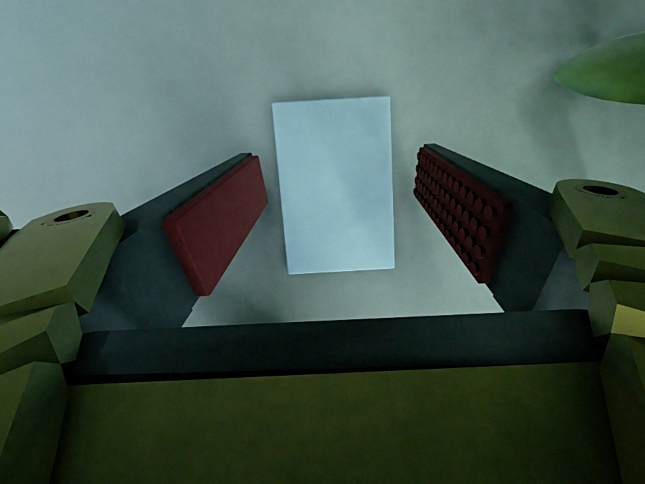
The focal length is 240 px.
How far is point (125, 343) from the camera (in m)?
0.023
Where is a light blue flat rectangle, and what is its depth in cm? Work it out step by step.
Position in the image: (331, 188)
Edges: (330, 99), (340, 271)
Apparent size = √((340 − 330)² + (271 − 99)²) = 172 px
Real size ≈ 8.4 cm
Depth = focal length × real size / apparent size = 240 × 8.4 / 172 = 11.7 cm
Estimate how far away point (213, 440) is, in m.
0.016
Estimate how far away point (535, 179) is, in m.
0.120
